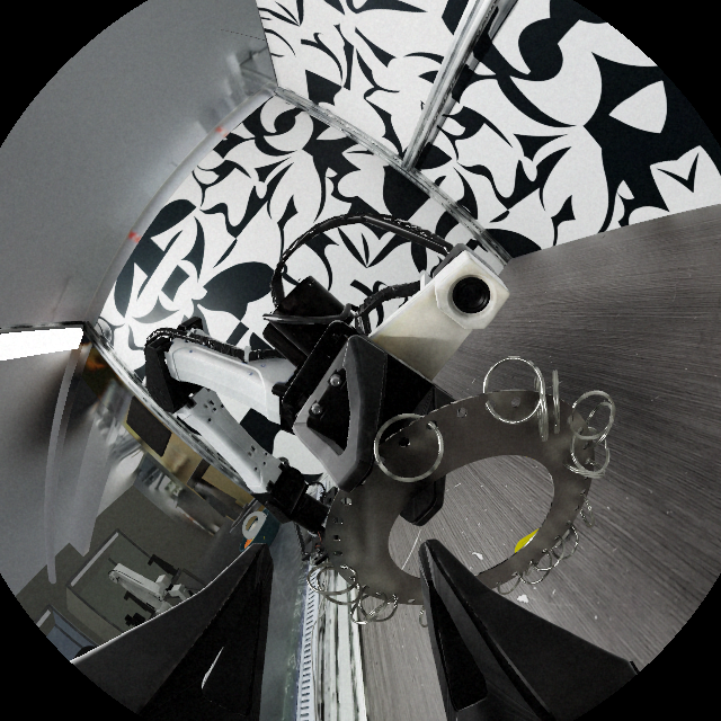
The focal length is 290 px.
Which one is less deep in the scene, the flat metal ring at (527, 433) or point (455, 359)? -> the flat metal ring at (527, 433)
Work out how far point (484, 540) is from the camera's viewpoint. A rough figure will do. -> 23cm
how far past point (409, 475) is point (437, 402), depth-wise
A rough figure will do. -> 4cm
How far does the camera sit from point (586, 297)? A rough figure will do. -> 32cm
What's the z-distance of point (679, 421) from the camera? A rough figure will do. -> 12cm
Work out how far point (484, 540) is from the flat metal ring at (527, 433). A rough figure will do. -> 21cm
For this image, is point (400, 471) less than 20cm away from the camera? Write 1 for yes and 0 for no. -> 1
